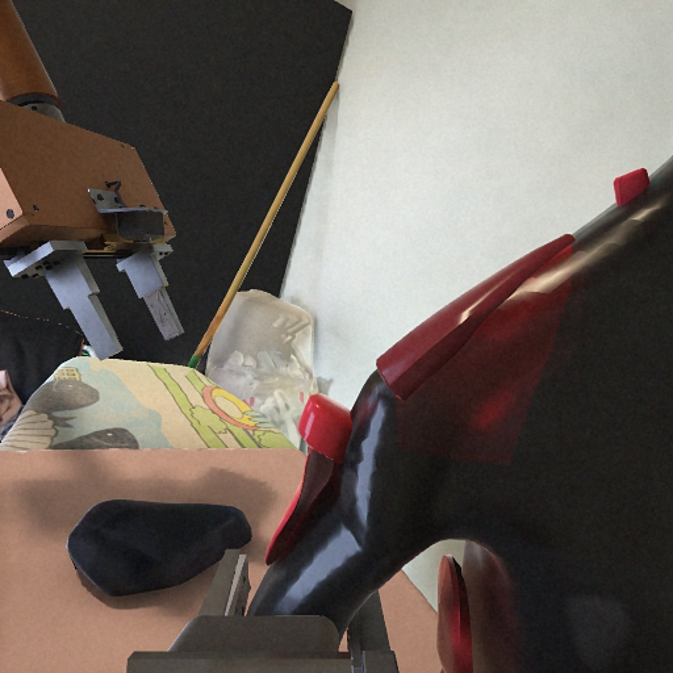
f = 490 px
Based on this photo, what's the distance between the small dark navy cloth near x=172, y=539 and the green rake near x=329, y=101?
1) 105.3 in 2) 180.2 in 3) 61.6 in 4) 36.0 in
Answer: 3)
What's the distance from my viewpoint to the spot at x=125, y=0?
1) 51.3 in 2) 25.1 in
Answer: 1)
If you stretched a string from the spot at x=185, y=36 straight to the spot at x=401, y=404, how long would it be?
1) 63.7 in 2) 98.2 in 3) 41.3 in
Answer: 1)
How far do you reckon the spot at x=125, y=0 is from the spot at x=225, y=483?
1) 222.3 in 2) 27.3 in 3) 54.9 in 4) 110.4 in
Answer: 3)
camera to the spot at x=514, y=552 distance pls
1) 4.0 in 2) 8.0 in 3) 2.0 in
Answer: 1)
What depth does the camera see the green rake near x=329, y=101 at?
1) 63.5 in 2) 106.7 in 3) 37.8 in
Answer: 1)
